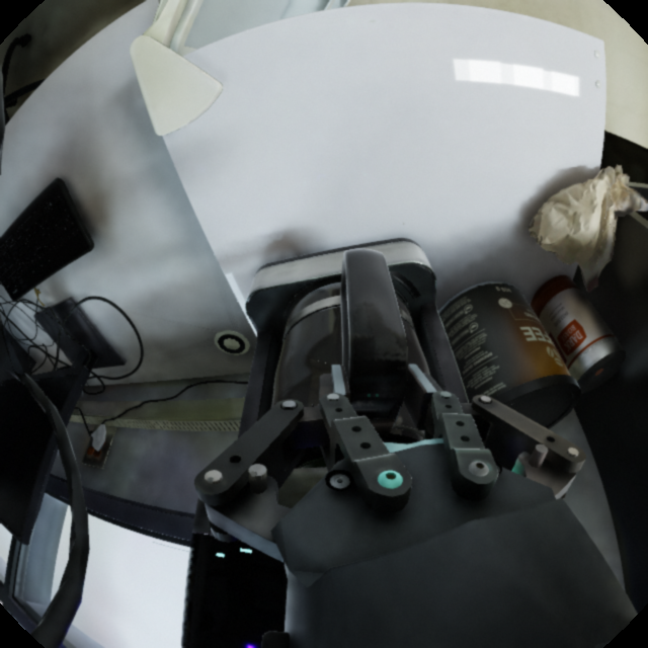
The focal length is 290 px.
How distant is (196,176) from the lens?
0.819 feet

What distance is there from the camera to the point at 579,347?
255 millimetres

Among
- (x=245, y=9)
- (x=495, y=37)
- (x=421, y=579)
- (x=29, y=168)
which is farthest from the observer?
(x=29, y=168)

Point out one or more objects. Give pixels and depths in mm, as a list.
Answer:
- keyboard (37, 247): 393 mm

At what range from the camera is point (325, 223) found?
0.29 meters

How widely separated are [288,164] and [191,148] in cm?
9.7

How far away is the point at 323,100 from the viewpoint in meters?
0.20

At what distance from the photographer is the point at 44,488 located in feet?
0.82

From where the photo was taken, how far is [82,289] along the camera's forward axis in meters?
0.51

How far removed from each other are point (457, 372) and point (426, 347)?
70 mm

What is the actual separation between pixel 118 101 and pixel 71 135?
116mm

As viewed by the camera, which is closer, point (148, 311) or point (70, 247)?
point (70, 247)

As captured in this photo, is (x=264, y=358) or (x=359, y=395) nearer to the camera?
(x=359, y=395)

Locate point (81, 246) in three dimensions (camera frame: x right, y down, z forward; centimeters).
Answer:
(-44.8, -14.3, 40.2)

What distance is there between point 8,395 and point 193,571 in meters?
0.80

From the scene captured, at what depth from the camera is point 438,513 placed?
6.1 cm

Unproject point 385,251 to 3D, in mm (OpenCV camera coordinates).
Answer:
(61, -72, 283)

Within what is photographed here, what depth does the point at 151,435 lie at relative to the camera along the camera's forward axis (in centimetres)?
64.7
